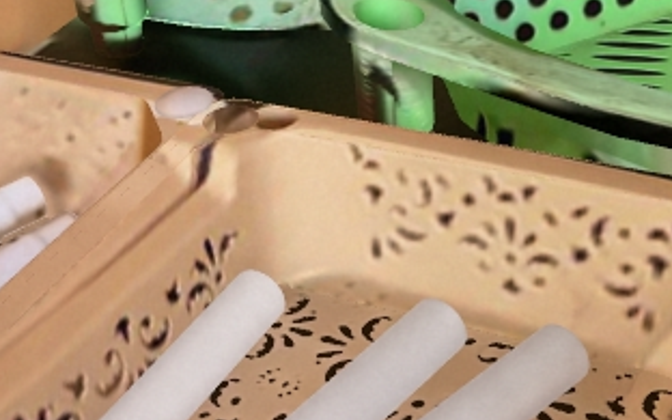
1. camera-to-spot at [645, 7] minus camera-to-spot at [386, 1]? I need it in cm.
~8.4cm.
2. Which of the spot at [640, 128] and the spot at [136, 16] is the camera farther from?
The spot at [136, 16].
3. Work out which of the spot at [134, 300] and the spot at [386, 52] is closer to the camera.
The spot at [134, 300].
4. Length of the straight line joining the spot at [640, 128] and the spot at [645, 7]? I need it in cm.
~18.8cm.
5. Tell me if the spot at [309, 166] is nearer to the camera than 100cm.
Yes.
6. need distance the spot at [309, 166] to the spot at [386, 52]
I need it in cm.
~6.3cm.
